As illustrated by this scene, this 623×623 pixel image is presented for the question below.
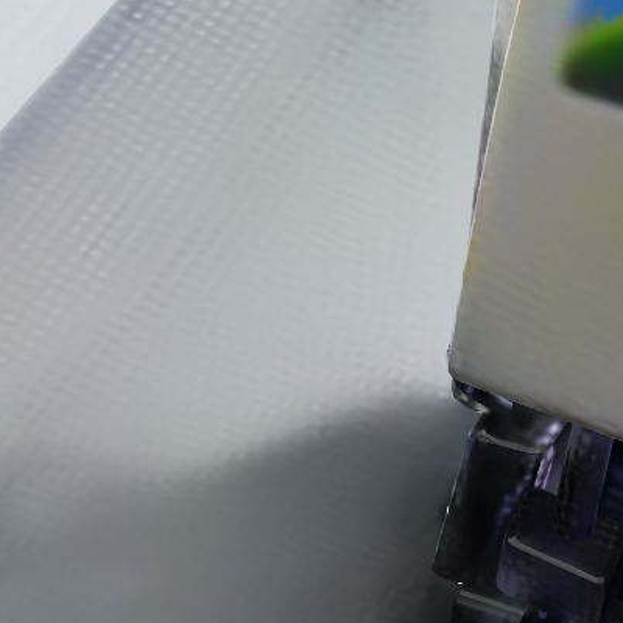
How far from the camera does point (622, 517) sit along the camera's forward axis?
0.462m

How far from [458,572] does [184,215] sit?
0.321ft

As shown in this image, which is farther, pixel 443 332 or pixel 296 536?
pixel 443 332

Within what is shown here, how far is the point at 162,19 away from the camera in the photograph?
586 mm

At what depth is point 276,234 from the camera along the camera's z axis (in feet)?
1.783

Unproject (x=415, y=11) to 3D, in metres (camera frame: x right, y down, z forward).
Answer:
(0.018, -0.051, 0.594)

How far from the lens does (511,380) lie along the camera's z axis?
41.8 cm

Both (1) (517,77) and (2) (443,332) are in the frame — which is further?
(2) (443,332)

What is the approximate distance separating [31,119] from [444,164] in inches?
2.63

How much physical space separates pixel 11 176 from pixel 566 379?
15.8 centimetres

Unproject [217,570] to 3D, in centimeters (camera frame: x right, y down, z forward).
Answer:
(-1.3, 3.6, 48.4)

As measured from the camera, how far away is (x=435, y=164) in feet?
1.841

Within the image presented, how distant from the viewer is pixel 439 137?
567 millimetres

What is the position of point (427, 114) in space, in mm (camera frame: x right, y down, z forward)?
(19, -32, 571)

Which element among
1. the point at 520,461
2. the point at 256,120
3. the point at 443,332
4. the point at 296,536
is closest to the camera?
the point at 520,461

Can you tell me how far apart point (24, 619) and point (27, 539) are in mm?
16

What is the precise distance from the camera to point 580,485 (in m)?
0.446

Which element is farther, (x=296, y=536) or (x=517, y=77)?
(x=296, y=536)

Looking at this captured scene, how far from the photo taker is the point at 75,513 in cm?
49.0

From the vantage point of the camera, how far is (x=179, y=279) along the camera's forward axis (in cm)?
53.3

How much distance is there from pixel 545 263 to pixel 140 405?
0.379 ft

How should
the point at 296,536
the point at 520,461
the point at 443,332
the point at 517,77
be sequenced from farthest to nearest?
the point at 443,332 → the point at 296,536 → the point at 520,461 → the point at 517,77
